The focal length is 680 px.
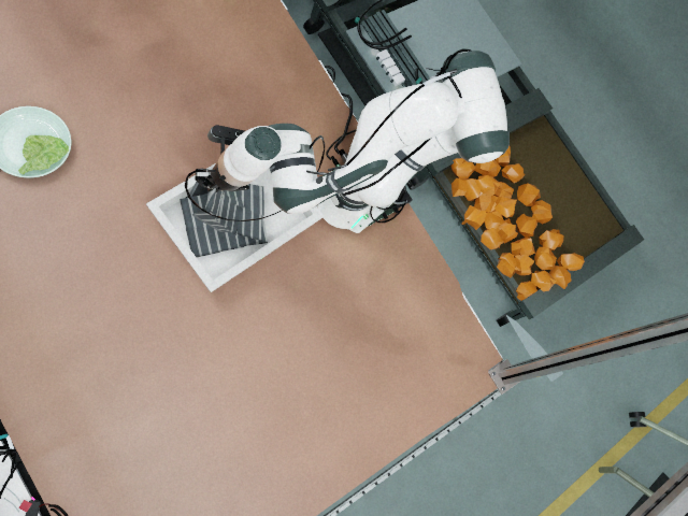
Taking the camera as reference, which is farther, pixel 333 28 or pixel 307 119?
pixel 333 28

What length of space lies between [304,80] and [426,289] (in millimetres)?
718

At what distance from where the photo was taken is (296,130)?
1414 mm

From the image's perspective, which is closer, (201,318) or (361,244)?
(201,318)

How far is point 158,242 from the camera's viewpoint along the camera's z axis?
1.78 m

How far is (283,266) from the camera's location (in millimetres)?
1848

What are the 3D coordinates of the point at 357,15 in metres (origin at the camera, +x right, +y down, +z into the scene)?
(0.061, -1.094, 3.084)

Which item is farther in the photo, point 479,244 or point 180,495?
point 479,244

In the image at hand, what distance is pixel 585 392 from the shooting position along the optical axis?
2.83 meters

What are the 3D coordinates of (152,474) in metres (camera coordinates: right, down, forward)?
(-0.453, 0.512, 1.614)

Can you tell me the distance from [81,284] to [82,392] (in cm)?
26.7

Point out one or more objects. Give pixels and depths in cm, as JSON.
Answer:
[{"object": "lettuce", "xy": [37, 145], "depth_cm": 175.5}, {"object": "pale green plate", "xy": [41, 120], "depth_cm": 178.2}]

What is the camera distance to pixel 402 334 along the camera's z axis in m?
1.88

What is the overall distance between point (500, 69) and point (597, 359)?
171.1 cm

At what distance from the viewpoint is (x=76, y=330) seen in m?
1.66

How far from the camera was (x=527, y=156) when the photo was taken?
2.84 m

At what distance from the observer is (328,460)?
1730 millimetres

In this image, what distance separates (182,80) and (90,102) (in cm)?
25.6
